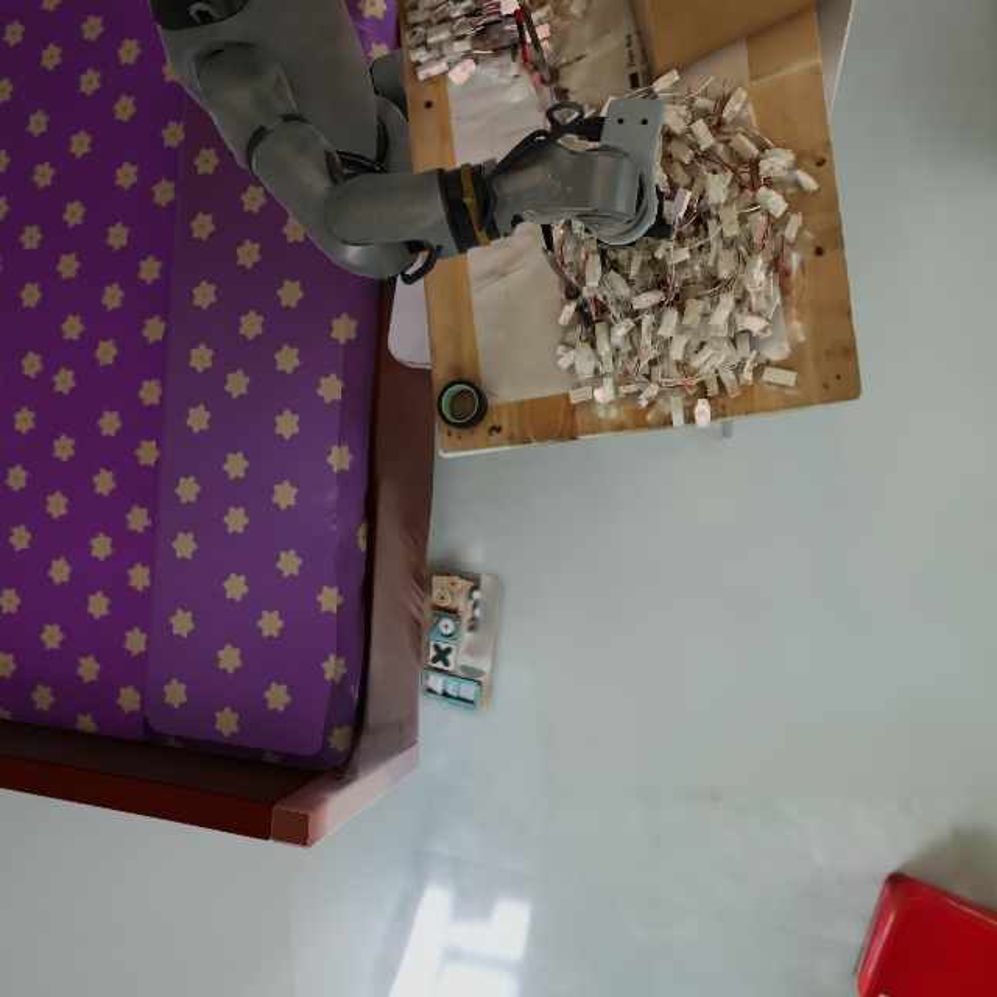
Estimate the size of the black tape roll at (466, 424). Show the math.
Physical size ≈ 5.6 cm
Edges: (444, 386), (479, 422)
Apparent size = √((479 − 444)² + (422 − 386)²) = 50 px
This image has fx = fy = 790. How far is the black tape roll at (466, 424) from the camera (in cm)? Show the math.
Distance = focal length × physical size / apparent size = 790 × 5.6 / 50 = 88.5 cm
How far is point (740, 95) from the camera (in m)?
0.786
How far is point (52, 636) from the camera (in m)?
1.465
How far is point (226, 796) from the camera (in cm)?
123.9
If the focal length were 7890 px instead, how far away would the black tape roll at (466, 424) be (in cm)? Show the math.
Distance = focal length × physical size / apparent size = 7890 × 5.6 / 50 = 883.7 cm
